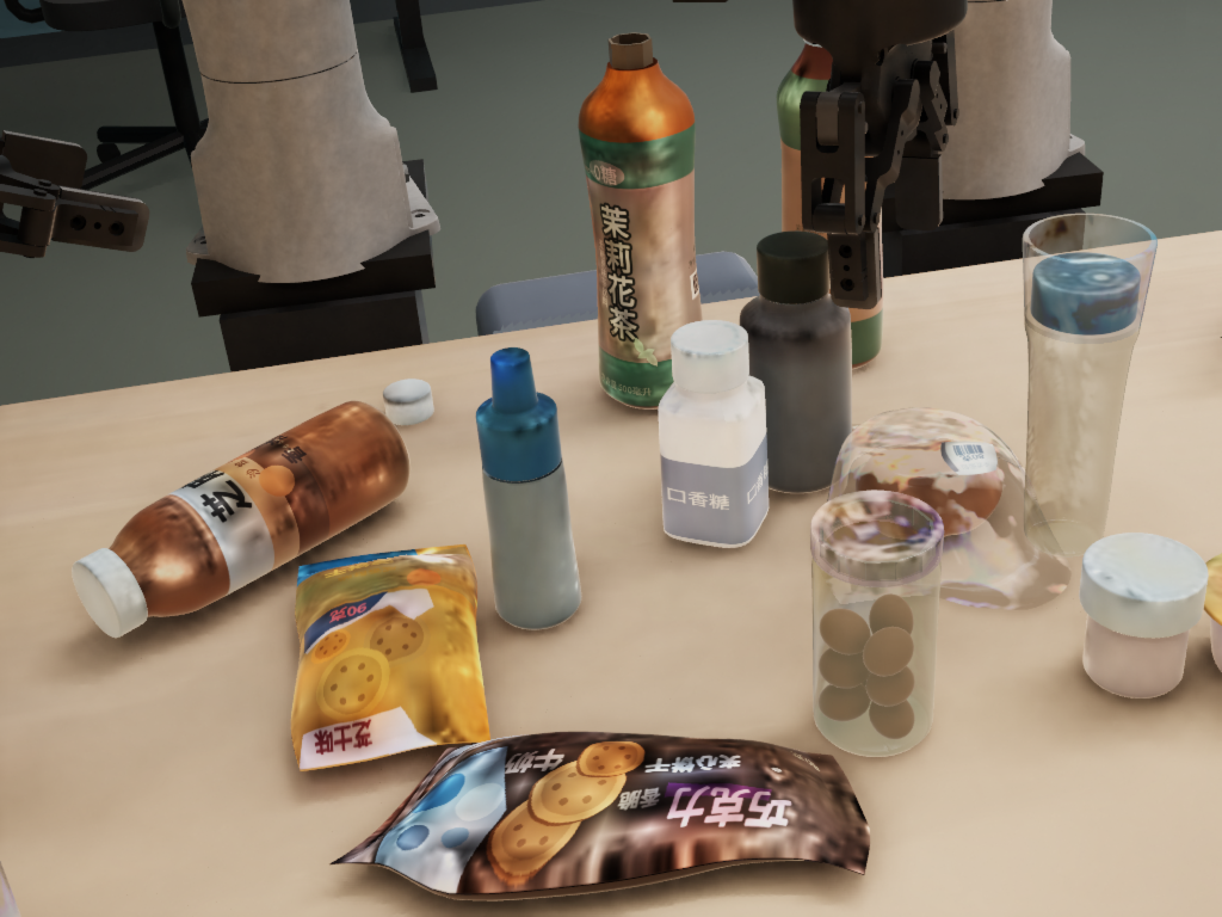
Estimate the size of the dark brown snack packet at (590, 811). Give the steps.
True size ≈ 19.3 cm
Endpoints: (379, 827), (854, 793)
Apparent size = √((854 − 379)² + (827 − 793)²) = 476 px
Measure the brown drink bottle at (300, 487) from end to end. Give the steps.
True size ≈ 15.9 cm
Endpoints: (134, 579), (400, 433)
Apparent size = √((400 − 134)² + (579 − 433)²) = 303 px
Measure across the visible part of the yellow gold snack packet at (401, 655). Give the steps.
True size ≈ 8.3 cm
Endpoints: (298, 666), (478, 648)
Apparent size = √((478 − 298)² + (666 − 648)²) = 181 px
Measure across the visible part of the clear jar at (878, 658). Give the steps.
True size ≈ 5.1 cm
Endpoints: (812, 657), (935, 660)
Apparent size = √((935 − 812)² + (660 − 657)²) = 123 px
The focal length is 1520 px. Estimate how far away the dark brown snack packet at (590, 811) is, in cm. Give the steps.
Depth = focal length × true size / apparent size = 1520 × 19.3 / 476 = 61.6 cm
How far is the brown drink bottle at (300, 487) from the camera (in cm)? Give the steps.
Depth = focal length × true size / apparent size = 1520 × 15.9 / 303 = 79.8 cm
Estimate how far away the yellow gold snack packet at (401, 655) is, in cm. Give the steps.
Depth = focal length × true size / apparent size = 1520 × 8.3 / 181 = 69.7 cm
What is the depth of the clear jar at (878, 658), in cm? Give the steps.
Depth = focal length × true size / apparent size = 1520 × 5.1 / 123 = 63.0 cm
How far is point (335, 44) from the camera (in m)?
1.030
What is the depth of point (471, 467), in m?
0.878
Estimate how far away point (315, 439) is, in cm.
79.7
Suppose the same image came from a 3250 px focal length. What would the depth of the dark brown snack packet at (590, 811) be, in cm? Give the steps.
Depth = focal length × true size / apparent size = 3250 × 19.3 / 476 = 131.8 cm
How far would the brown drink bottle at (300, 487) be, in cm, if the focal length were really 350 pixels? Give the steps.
Depth = focal length × true size / apparent size = 350 × 15.9 / 303 = 18.4 cm
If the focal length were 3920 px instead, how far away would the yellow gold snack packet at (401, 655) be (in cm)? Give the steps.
Depth = focal length × true size / apparent size = 3920 × 8.3 / 181 = 179.8 cm
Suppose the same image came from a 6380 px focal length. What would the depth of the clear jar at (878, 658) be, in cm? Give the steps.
Depth = focal length × true size / apparent size = 6380 × 5.1 / 123 = 264.5 cm
